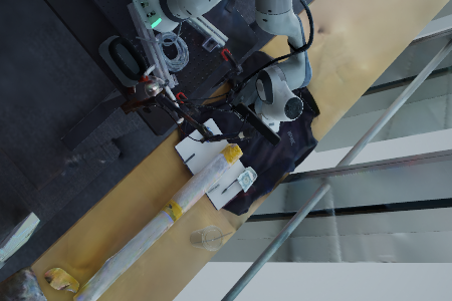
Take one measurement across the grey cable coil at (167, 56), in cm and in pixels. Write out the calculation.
Physical size ~ 14.3 cm
Endpoints: (159, 33), (172, 71)
Size in the image = sqrt((172 - 159)**2 + (71 - 33)**2) = 40 px
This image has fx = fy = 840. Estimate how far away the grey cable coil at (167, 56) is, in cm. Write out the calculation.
Depth = focal length * physical size / size in the image = 840 * 14.3 / 40 = 300.3 cm
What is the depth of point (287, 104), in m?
2.57
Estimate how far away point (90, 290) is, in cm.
288.3
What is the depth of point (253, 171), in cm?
331.4
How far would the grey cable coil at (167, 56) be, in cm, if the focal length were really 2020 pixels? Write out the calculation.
Depth = focal length * physical size / size in the image = 2020 * 14.3 / 40 = 722.1 cm
